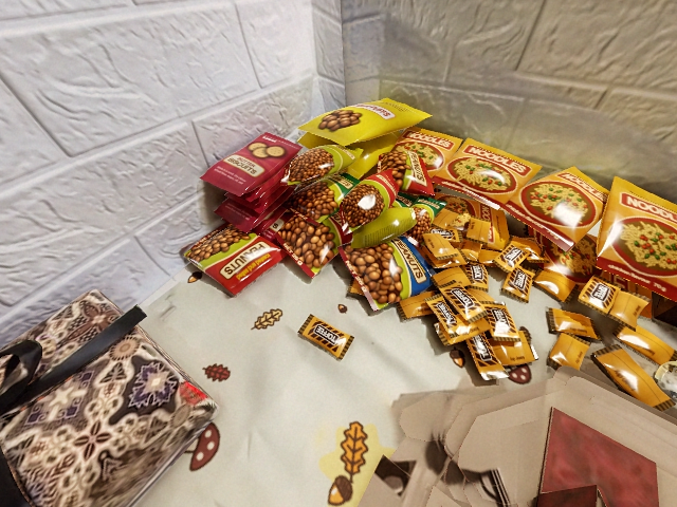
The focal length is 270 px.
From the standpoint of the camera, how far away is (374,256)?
32.1 centimetres

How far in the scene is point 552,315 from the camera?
30.0cm

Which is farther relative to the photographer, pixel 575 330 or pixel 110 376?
pixel 575 330

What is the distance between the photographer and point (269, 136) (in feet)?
1.24

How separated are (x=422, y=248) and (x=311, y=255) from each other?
0.474 ft

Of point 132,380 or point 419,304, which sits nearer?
point 132,380

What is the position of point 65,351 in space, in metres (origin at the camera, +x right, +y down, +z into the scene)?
(-0.203, 0.073, 0.203)

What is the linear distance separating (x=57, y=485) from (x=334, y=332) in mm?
210

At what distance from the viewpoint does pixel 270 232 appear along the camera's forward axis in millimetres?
380

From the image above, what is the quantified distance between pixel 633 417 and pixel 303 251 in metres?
0.35

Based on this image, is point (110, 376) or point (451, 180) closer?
point (110, 376)

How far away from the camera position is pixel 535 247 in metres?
0.34

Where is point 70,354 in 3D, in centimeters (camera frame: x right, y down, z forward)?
(-19.1, 7.2, 19.5)

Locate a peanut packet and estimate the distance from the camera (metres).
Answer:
(238, 251), 0.336 metres

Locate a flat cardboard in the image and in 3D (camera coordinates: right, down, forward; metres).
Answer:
(458, 432), at (0.100, 0.150, 0.228)

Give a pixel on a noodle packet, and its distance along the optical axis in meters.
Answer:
[566, 221], 0.323 meters

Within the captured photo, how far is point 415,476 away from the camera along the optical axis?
21.4cm

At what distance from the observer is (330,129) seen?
0.37 meters

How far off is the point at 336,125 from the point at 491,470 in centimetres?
39.3

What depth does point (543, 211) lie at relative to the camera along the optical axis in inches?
13.20
